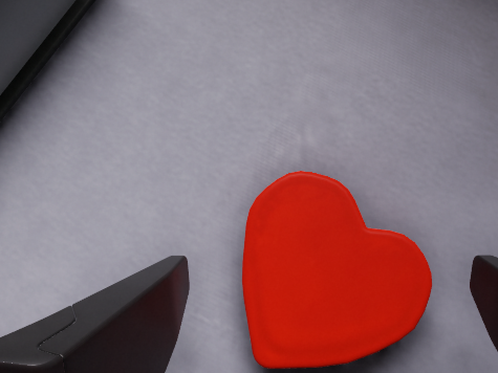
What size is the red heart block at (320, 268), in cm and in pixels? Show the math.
True size ≈ 5.3 cm
Endpoints: (242, 271), (428, 264)
Apparent size = √((428 - 242)² + (271 - 264)²) = 186 px
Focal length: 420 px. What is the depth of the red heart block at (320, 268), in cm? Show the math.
Distance = focal length × true size / apparent size = 420 × 5.3 / 186 = 12.0 cm
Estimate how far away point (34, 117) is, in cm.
14.5
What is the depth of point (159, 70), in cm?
14.8
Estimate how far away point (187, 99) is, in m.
0.146
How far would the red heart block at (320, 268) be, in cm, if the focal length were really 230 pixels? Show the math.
Distance = focal length × true size / apparent size = 230 × 5.3 / 186 = 6.6 cm
